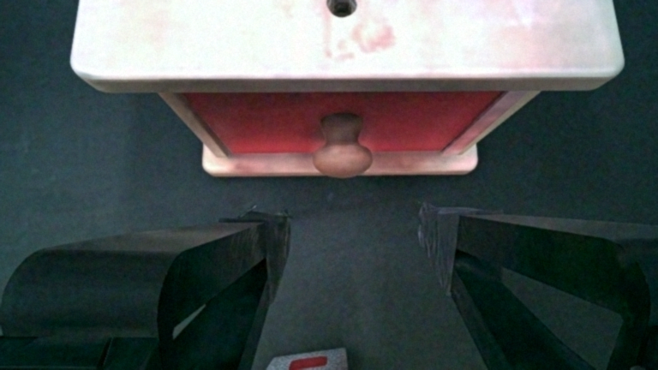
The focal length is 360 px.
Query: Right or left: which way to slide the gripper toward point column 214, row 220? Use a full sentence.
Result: In the photo, point column 214, row 220 is found to the left of the gripper.
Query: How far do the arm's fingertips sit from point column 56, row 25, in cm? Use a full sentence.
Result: From the end effector fingertips to point column 56, row 25 it is 22.9 centimeters.
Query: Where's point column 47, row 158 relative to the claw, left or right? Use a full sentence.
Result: In this image, point column 47, row 158 sits on the gripper's left.
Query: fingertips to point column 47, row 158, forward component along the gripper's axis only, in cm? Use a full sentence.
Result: Point column 47, row 158 lies ahead of the gripper tips, along the gripper axis, by 8.3 centimeters.
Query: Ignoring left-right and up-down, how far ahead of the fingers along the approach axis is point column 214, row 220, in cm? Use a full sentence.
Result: Only counting the approach direction, point column 214, row 220 is forward of the fingertip plane by 6.4 centimeters.
